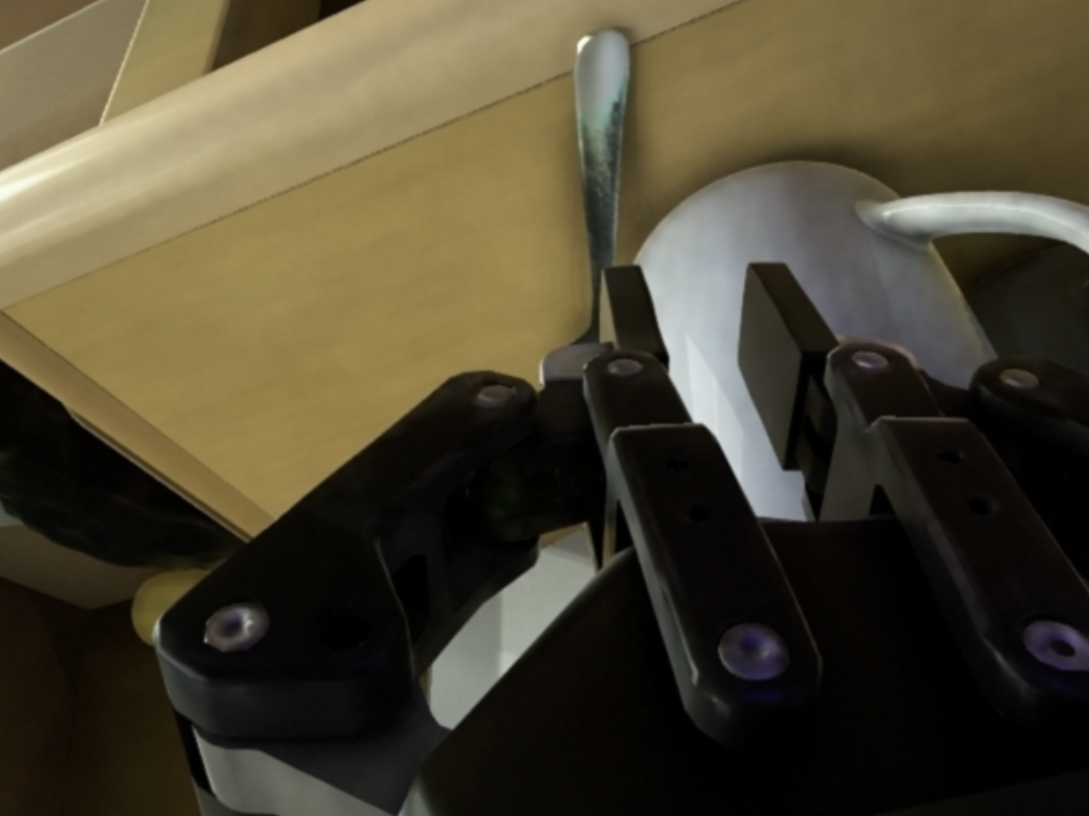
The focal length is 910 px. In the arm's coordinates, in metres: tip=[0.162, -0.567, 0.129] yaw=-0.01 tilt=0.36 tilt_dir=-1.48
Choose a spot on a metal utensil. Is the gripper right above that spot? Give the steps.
Metal utensil: pixel (597, 129)
Where the gripper would land: (634, 89)
Offset right in the picture ≈ -0.009 m
Offset up in the picture ≈ -0.007 m
Picture right, in the arm's axes = (cos(yaw), sin(yaw)) = (cos(-0.01), sin(-0.01)) = (1.000, -0.010)
Picture up, in the arm's axes = (-sin(yaw), cos(yaw)) = (0.010, 1.000)
Move = offset right × picture right + offset up × picture up = -0.009 × (1.000, -0.010) + (-0.007) × (0.010, 1.000) = (-0.009, -0.007) m
Target = tip + move = (0.162, -0.567) + (-0.009, -0.007) = (0.153, -0.574) m
Length of the move = √((-0.009)² + (-0.007)²) = 0.011 m
Lined up (within 0.02 m)? 0.011 < 0.02, so yes
